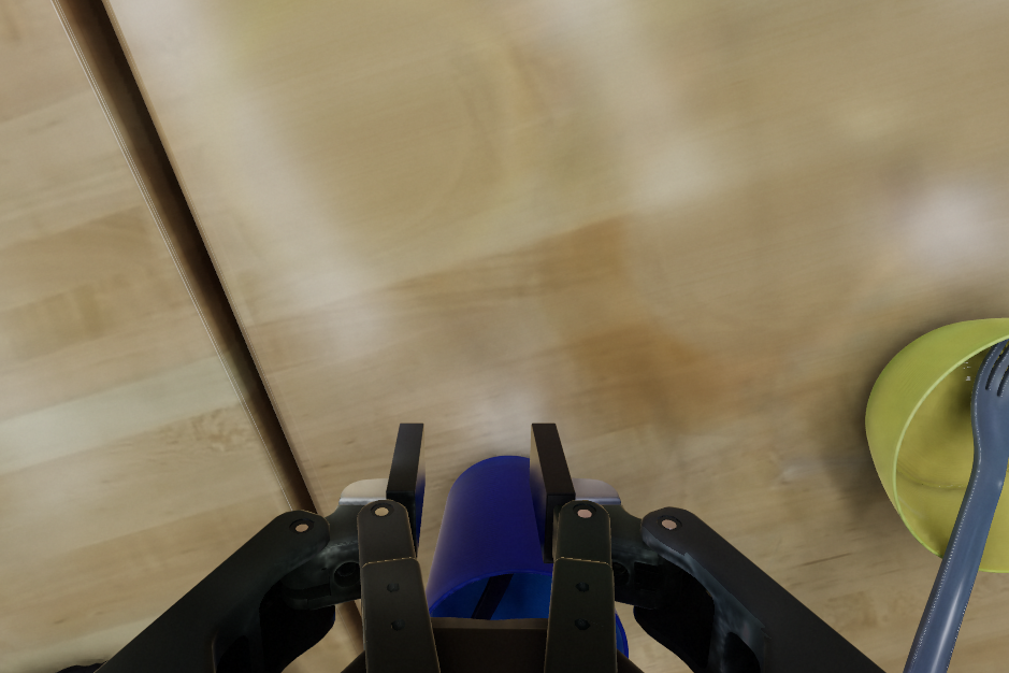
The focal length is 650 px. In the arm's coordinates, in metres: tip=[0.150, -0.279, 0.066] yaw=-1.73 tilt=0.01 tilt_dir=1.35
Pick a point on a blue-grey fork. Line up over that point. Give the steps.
Blue-grey fork: at (973, 537)
Going straight down, the gripper lands at: (475, 323)
Gap right in the image ≈ 0.219 m
Gap up in the image ≈ -0.081 m
Image right, in the arm's axes = (cos(yaw), sin(yaw)) = (cos(-1.73), sin(-1.73)) = (-0.159, -0.987)
Image up, in the arm's axes = (-sin(yaw), cos(yaw)) = (0.987, -0.159)
Move = gap right × image right + gap up × image up = 0.219 × (-0.159, -0.987) + (-0.081) × (0.987, -0.159) = (-0.115, -0.203) m
Goal = tip + move = (0.150, -0.279) + (-0.115, -0.203) = (0.035, -0.482) m
Length of the move = √((-0.115)² + (-0.203)²) = 0.233 m
Lined up before the move (within 0.02 m)? 0.233 ≥ 0.02, so no
